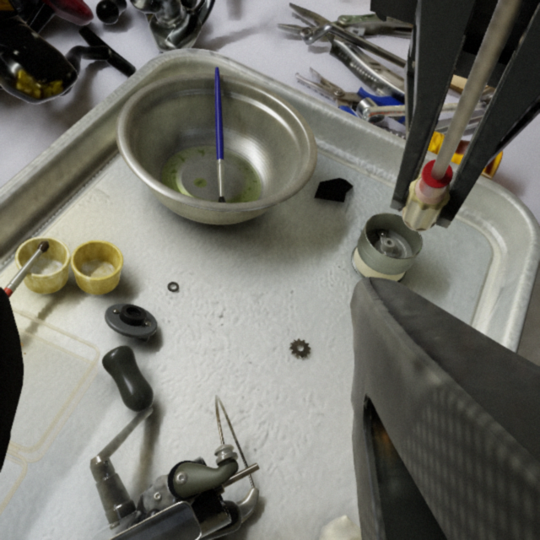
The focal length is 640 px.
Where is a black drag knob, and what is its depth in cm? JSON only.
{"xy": [134, 323], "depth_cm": 36.2}
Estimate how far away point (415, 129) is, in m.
0.224
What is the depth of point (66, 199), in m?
0.426
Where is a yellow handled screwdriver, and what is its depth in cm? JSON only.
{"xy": [440, 169], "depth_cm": 19.1}
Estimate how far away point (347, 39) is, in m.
0.575
